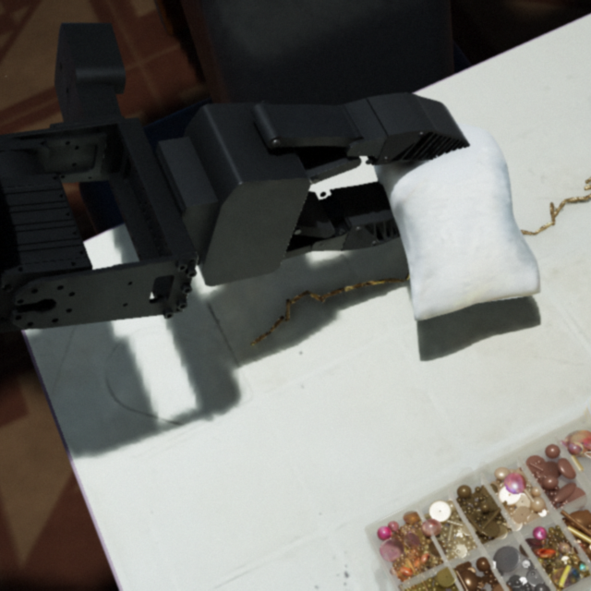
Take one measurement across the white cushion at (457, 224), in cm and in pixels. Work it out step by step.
Actual size ≈ 8.5 cm
Endpoints: (439, 156), (479, 302)
Apparent size = sqrt((479 - 439)^2 + (302 - 156)^2) = 151 px
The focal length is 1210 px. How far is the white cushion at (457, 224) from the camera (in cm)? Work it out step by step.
Distance from the camera = focal length * actual size / apparent size = 1210 * 8.5 / 151 = 68.1 cm
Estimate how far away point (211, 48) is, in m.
0.855
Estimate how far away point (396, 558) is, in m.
0.646
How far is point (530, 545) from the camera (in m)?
0.635
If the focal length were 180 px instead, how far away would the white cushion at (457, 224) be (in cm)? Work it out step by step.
Distance from the camera = focal length * actual size / apparent size = 180 * 8.5 / 151 = 10.1 cm
